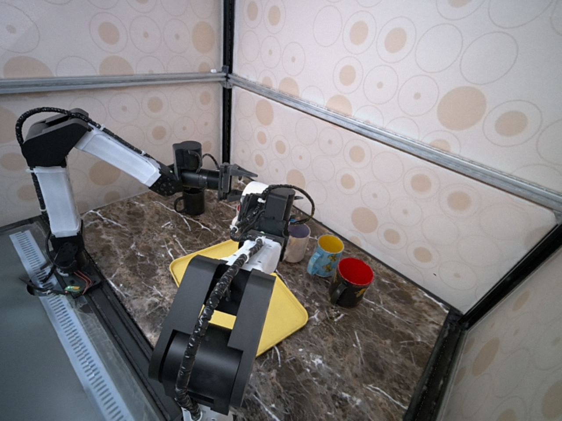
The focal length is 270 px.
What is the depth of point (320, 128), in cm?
98.4
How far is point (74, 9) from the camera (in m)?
0.732
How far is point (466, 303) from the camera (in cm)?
85.7
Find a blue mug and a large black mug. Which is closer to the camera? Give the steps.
Blue mug: pixel (324, 266), depth ≈ 84.3 cm
Large black mug: pixel (353, 285), depth ≈ 73.2 cm
Comparison: 73.2 < 84.3
Closer to the camera: large black mug
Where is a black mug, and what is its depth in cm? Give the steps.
Location: (198, 198)
Edge pixels: (174, 201), (205, 201)
Span in pixels = 205 - 174 = 31 px
Physical span ≈ 10.9 cm
Depth = focal length * physical span / span in pixels = 270 * 10.9 / 31 = 94.9 cm
